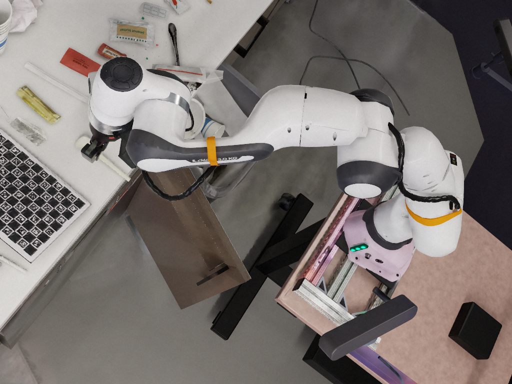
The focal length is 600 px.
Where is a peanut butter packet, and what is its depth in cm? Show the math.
Location: (145, 37)
Edge pixels: (110, 30), (154, 35)
Apparent span = sqrt((154 - 110)^2 + (35 - 30)^2) = 44 px
True span ≈ 11.2 cm
Distance = focal length * true span / apparent span = 600 * 11.2 / 44 = 152.7 cm
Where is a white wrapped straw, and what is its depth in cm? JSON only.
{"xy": [47, 77], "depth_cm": 139.6}
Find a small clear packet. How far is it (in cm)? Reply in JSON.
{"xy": [37, 139], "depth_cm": 134.9}
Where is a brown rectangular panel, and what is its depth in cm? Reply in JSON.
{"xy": [194, 269], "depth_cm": 178.0}
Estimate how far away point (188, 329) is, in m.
2.21
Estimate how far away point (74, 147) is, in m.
1.38
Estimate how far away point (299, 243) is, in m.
1.89
